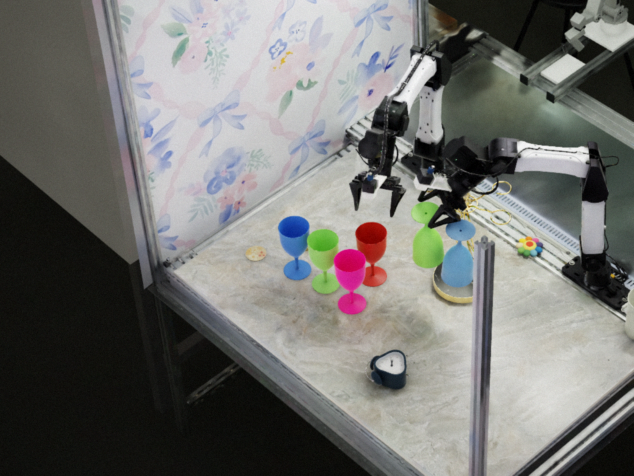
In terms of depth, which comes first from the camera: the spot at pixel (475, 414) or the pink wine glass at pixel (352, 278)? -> the spot at pixel (475, 414)
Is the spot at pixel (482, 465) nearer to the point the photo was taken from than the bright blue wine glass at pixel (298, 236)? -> yes
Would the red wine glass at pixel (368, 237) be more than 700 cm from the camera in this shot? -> no
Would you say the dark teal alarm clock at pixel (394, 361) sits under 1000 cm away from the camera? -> yes
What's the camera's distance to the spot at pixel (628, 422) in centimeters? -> around 432 cm
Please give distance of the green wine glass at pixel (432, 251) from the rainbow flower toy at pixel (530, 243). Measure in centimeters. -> around 38 cm
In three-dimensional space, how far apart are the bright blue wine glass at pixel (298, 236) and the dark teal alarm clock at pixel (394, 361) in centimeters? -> around 47 cm
